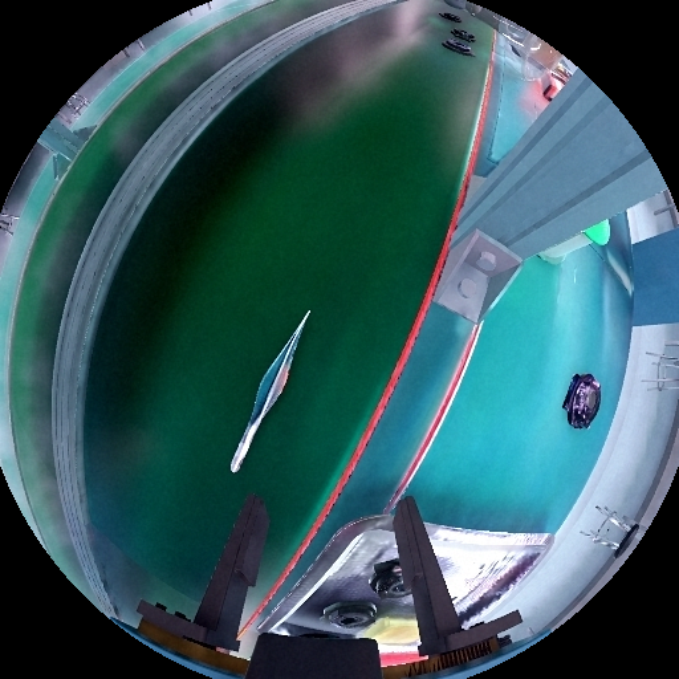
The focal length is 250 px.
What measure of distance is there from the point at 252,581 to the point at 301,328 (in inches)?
5.45

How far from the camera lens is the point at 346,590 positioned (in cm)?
13.9

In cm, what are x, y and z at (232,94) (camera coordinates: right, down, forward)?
(-11.4, -26.2, 15.6)

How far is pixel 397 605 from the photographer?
13.9 centimetres

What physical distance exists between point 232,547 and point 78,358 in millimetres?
225

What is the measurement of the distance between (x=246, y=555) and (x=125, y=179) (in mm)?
312

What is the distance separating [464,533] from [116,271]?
35.4 centimetres

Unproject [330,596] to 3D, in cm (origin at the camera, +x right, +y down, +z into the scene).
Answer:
(-0.8, 23.0, 13.9)

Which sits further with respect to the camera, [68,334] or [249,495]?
[68,334]

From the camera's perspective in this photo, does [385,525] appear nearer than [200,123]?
Yes

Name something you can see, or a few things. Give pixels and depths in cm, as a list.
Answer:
- tweezers (275,386): 14.9 cm

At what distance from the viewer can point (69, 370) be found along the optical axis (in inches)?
5.57

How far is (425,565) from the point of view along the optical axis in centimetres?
6.1

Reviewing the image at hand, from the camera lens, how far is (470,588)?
14.1cm

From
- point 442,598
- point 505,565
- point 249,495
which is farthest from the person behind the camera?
point 505,565

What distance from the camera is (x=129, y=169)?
0.15 m

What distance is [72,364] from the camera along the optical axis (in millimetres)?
142

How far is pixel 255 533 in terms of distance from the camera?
8.0 centimetres
